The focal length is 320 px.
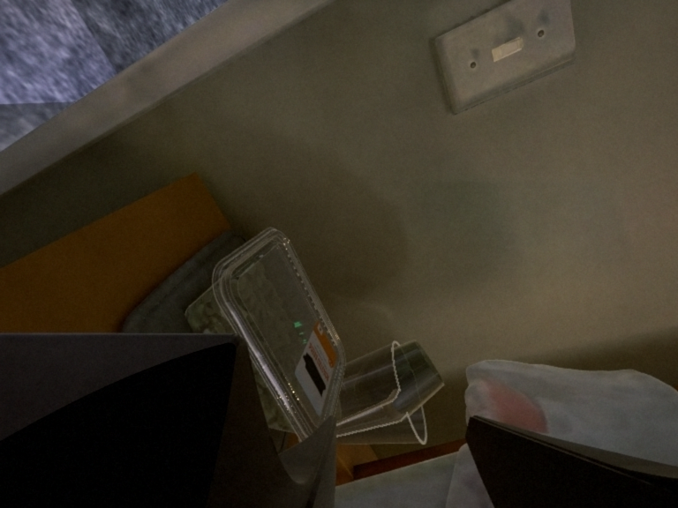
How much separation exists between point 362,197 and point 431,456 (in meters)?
0.371

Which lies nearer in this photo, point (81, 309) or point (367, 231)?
point (81, 309)

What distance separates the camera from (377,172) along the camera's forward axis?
373 mm

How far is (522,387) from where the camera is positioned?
7.57 inches

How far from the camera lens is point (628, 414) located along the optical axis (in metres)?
0.152

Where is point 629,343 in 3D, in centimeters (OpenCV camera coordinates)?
(41.2, 12.7, 44.9)

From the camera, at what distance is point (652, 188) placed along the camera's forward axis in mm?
350

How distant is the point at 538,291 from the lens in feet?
1.395

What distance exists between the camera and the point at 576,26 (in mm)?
291

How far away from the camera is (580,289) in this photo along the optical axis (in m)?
0.417

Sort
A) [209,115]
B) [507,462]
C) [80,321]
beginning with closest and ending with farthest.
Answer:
[507,462]
[80,321]
[209,115]

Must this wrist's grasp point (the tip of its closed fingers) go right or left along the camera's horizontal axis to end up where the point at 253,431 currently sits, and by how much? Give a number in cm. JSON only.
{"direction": "left", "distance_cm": 2.9}

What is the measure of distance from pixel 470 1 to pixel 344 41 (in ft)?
0.389

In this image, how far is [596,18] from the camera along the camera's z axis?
0.942 feet

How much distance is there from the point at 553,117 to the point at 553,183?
7.2cm

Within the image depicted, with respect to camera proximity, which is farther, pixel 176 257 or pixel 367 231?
pixel 367 231

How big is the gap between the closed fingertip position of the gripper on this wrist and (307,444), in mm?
56

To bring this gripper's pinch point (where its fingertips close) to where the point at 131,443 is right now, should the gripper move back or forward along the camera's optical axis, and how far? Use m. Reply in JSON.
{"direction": "back", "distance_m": 0.091}

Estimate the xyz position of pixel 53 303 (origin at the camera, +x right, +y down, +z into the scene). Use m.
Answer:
(-0.171, 0.030, 0.189)

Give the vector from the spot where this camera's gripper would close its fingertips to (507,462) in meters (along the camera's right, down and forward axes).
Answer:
(0.025, -0.004, -0.027)

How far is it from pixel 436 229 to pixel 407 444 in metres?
0.449

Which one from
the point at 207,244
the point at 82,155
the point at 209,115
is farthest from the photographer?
the point at 82,155

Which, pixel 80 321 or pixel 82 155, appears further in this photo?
pixel 82 155

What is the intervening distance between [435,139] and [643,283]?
330mm

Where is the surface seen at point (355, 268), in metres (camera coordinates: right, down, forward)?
(0.023, 0.020, 0.438)

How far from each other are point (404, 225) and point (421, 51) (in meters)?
0.185

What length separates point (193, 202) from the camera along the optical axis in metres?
0.343
